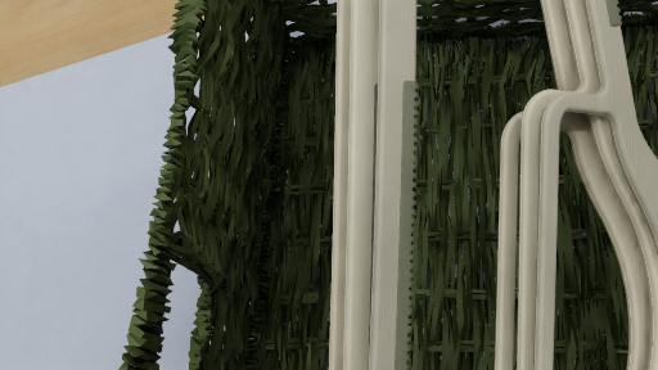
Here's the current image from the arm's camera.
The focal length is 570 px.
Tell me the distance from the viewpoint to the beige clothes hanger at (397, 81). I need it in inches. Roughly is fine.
6

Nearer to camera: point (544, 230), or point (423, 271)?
point (544, 230)

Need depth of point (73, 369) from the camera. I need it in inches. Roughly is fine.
11

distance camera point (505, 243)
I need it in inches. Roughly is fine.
7

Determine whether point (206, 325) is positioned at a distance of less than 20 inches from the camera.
yes

